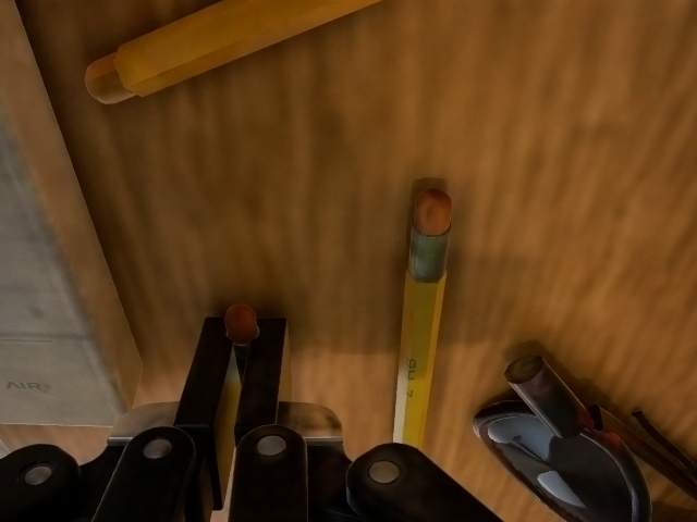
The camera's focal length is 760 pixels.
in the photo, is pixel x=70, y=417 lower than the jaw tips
Yes.
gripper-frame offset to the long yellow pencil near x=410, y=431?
In gripper coordinates, the offset from the fingertips to the long yellow pencil near x=410, y=431 is 37 mm to the right, 28 mm down and 5 mm forward.
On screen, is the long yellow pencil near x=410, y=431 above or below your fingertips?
In the photo, the long yellow pencil near x=410, y=431 is below the fingertips.
